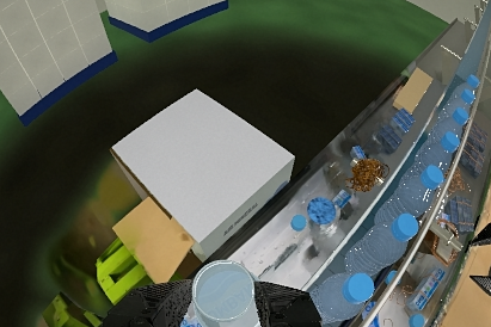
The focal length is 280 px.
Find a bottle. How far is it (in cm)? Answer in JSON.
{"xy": [382, 248], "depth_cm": 33.7}
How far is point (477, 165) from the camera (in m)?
0.642
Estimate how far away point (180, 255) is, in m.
0.481
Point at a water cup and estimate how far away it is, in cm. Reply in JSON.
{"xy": [213, 291], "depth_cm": 18.2}
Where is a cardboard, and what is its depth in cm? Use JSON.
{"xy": [407, 94], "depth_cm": 78.9}
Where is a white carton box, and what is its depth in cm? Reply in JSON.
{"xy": [188, 155], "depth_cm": 54.4}
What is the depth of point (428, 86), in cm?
82.5
